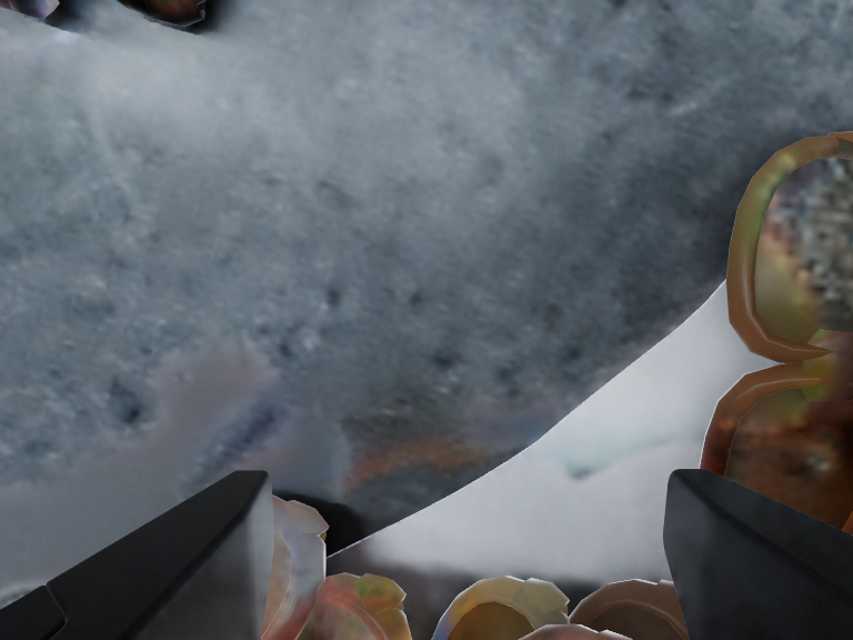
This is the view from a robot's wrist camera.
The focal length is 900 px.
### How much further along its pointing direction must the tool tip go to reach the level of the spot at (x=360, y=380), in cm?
11.2 cm.

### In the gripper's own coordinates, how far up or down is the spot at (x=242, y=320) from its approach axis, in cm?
Down by 1.1 cm.

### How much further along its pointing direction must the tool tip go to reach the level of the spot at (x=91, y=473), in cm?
11.0 cm.

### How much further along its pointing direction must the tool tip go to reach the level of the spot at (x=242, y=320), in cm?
11.4 cm.

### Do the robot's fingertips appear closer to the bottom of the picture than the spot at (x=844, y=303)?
Yes.

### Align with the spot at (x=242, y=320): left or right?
Left.

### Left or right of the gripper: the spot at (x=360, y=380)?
Left.

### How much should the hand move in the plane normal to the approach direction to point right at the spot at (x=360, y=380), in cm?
Left by 1.9 cm, down by 2.6 cm.

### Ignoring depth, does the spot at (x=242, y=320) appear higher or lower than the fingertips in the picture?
Higher.

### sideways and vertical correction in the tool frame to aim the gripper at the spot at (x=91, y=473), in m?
Left by 0.086 m, down by 0.049 m.

